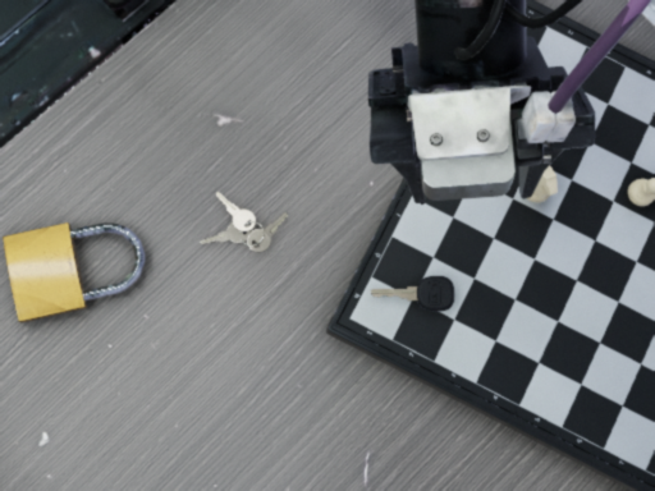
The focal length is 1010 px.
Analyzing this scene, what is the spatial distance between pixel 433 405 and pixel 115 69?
36.4 cm

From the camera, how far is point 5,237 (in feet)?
2.502

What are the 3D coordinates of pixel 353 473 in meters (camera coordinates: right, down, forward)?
(0.020, 0.172, 0.764)

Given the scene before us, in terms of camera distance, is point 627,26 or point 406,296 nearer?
point 627,26

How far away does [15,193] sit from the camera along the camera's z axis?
0.783m

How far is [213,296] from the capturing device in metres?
0.780

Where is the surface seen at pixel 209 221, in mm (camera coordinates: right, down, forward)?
(-92, -18, 790)

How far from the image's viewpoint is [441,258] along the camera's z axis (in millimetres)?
776

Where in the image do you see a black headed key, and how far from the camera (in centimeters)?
(435,289), 76.6 centimeters

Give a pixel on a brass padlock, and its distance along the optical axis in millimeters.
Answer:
(33,272), 755 millimeters

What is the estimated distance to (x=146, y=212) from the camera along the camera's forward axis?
0.788 metres

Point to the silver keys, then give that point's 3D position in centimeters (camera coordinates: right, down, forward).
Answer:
(262, 238), at (-5.0, -0.5, 78.4)

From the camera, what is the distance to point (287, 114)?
810mm

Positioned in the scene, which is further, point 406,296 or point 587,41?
point 587,41

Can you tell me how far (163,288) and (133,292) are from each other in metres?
0.022

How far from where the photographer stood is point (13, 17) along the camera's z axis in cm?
80.5

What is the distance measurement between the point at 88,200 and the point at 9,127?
85mm

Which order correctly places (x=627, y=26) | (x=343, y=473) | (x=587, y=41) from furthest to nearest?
1. (x=587, y=41)
2. (x=343, y=473)
3. (x=627, y=26)

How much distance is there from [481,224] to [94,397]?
1.058 ft

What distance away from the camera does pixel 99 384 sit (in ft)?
2.500
